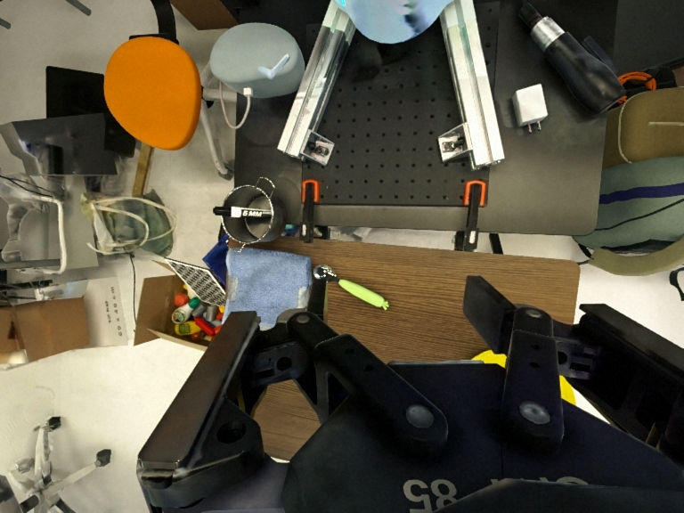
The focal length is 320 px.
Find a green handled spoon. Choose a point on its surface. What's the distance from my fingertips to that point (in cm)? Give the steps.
Where the fingertips would meet: pixel (392, 287), depth ≈ 17.0 cm
Green handled spoon: pixel (369, 294), depth ≈ 56.5 cm
Ahead = object depth − fingertip depth = 56.5 − 17.0 = 39.5 cm
Right of the fingertips ≈ 2.2 cm
Down from the fingertips ≈ 5.1 cm
Straight-line distance = √(ahead² + right² + down²) = √(39.5² + 2.2² + 5.1²) = 39.9 cm
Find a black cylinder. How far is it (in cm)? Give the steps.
Location: (598, 84)
Edges: (547, 16), (613, 105)
Size in the image = √((613 − 547)² + (105 − 16)²) = 111 px
Real size ≈ 15.6 cm
Distance from the camera = focal length × real size / size in the image = 320 × 15.6 / 111 = 45.0 cm
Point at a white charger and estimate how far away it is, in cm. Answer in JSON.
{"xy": [534, 107], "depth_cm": 45.8}
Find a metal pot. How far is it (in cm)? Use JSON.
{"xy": [255, 194], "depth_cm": 57.8}
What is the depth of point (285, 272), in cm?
58.1
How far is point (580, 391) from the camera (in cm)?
11.4
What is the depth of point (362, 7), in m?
0.425
